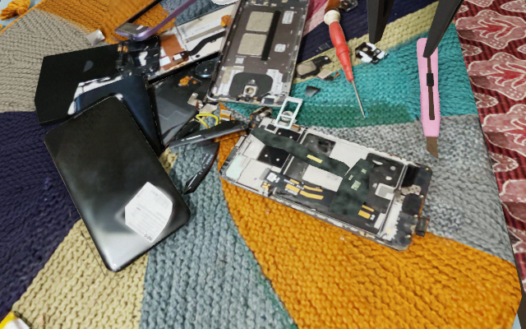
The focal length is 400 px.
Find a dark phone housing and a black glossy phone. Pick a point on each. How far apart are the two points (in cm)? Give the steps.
Dark phone housing: pixel (262, 75), depth: about 36.7 cm
Black glossy phone: pixel (140, 187), depth: about 30.5 cm
Difference across the image: about 13.6 cm
Depth difference = 36.7 - 30.5 = 6.2 cm
Total distance = sqrt(difference across the image^2 + depth difference^2) = sqrt(13.6^2 + 6.2^2) = 14.9 cm
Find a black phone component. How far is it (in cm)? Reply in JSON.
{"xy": [353, 193], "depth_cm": 28.2}
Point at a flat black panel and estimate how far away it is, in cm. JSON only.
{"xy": [49, 95], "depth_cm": 38.5}
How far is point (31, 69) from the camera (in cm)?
42.0
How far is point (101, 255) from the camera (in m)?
0.281
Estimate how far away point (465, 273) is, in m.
0.249
